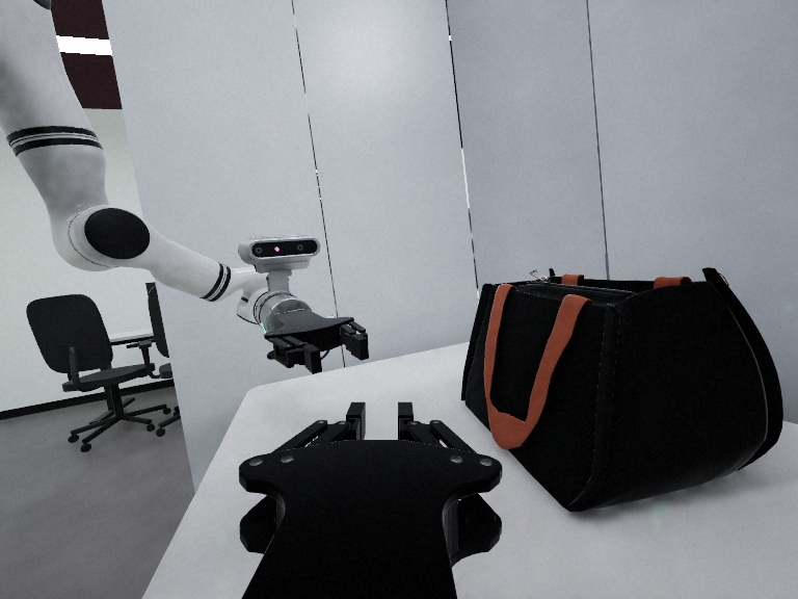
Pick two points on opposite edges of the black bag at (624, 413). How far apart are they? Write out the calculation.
Real size ≈ 23.1 cm
Edge pixels: (598, 279), (642, 499)
Apparent size = √((642 − 598)² + (499 − 279)²) = 224 px
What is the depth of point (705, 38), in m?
0.37
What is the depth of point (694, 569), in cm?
19.5
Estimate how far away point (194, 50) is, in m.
0.74
